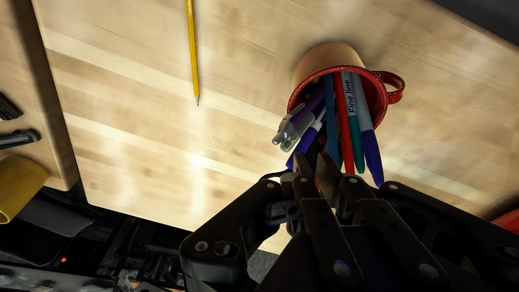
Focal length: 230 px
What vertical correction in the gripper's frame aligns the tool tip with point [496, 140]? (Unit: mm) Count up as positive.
-37
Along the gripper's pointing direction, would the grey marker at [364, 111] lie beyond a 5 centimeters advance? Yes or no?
yes
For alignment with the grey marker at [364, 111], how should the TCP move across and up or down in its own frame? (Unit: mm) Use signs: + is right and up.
(65, 22)
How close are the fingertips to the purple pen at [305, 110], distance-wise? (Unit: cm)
7.2
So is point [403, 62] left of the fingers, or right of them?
right
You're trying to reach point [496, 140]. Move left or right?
right
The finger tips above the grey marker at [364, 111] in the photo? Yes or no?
no
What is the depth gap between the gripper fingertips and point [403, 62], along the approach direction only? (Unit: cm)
12.6
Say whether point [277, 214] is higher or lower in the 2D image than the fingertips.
lower
